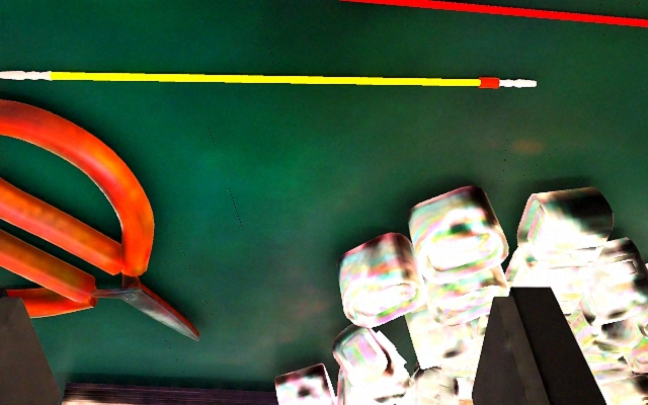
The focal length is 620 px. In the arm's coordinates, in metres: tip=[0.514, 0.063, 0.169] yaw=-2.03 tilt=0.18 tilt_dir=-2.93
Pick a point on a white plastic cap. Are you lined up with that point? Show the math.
White plastic cap: pixel (379, 270)
Spot straight below the gripper: (248, 71)
Offset right in the image ≈ 0.039 m
Offset up in the image ≈ -0.074 m
Image right, in the arm's axes = (cos(yaw), sin(yaw)) = (cos(-2.03), sin(-2.03)) = (-0.443, -0.896)
Image up, in the arm's axes = (-sin(yaw), cos(yaw)) = (0.896, -0.443)
Move = offset right · image right + offset up · image up = 0.039 · (-0.443, -0.896) + (-0.074) · (0.896, -0.443) = (-0.084, -0.002) m
New position = tip + move = (0.514, 0.063) + (-0.084, -0.002) = (0.430, 0.061) m
Length of the move = √((-0.084)² + (-0.002)²) = 0.084 m
Lined up (within 0.02 m)? 0.084 ≥ 0.02, so no
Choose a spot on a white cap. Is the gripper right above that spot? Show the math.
White cap: pixel (358, 346)
Spot straight below the gripper: (248, 71)
Offset right in the image ≈ 0.034 m
Offset up in the image ≈ -0.128 m
Image right, in the arm's axes = (cos(yaw), sin(yaw)) = (cos(-2.03), sin(-2.03)) = (-0.443, -0.896)
Image up, in the arm's axes = (-sin(yaw), cos(yaw)) = (0.896, -0.443)
Move = offset right · image right + offset up · image up = 0.034 · (-0.443, -0.896) + (-0.128) · (0.896, -0.443) = (-0.130, 0.026) m
New position = tip + move = (0.514, 0.063) + (-0.130, 0.026) = (0.384, 0.089) m
Length of the move = √((-0.130)² + 0.026²) = 0.133 m
Lined up (within 0.02 m)? 0.133 ≥ 0.02, so no
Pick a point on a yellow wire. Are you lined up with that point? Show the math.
Yellow wire: pixel (411, 81)
Spot straight below the gripper: (248, 71)
Offset right in the image ≈ 0.046 m
Offset up in the image ≈ -0.005 m
Image right, in the arm's axes = (cos(yaw), sin(yaw)) = (cos(-2.03), sin(-2.03)) = (-0.443, -0.896)
Image up, in the arm's axes = (-sin(yaw), cos(yaw)) = (0.896, -0.443)
Move = offset right · image right + offset up · image up = 0.046 · (-0.443, -0.896) + (-0.005) · (0.896, -0.443) = (-0.025, -0.039) m
New position = tip + move = (0.514, 0.063) + (-0.025, -0.039) = (0.489, 0.024) m
Length of the move = √((-0.025)² + (-0.039)²) = 0.046 m
Lined up (within 0.02 m)? 0.046 ≥ 0.02, so no
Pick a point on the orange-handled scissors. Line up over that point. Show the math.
Orange-handled scissors: pixel (130, 204)
Spot straight below the gripper: (248, 71)
Offset right in the image ≈ -0.040 m
Offset up in the image ≈ -0.038 m
Image right, in the arm's axes = (cos(yaw), sin(yaw)) = (cos(-2.03), sin(-2.03)) = (-0.443, -0.896)
Image up, in the arm's axes = (-sin(yaw), cos(yaw)) = (0.896, -0.443)
Move = offset right · image right + offset up · image up = -0.040 · (-0.443, -0.896) + (-0.038) · (0.896, -0.443) = (-0.016, 0.053) m
New position = tip + move = (0.514, 0.063) + (-0.016, 0.053) = (0.498, 0.116) m
Length of the move = √((-0.016)² + 0.053²) = 0.055 m
Lined up to begin with (within 0.02 m)? 0.055 ≥ 0.02, so no
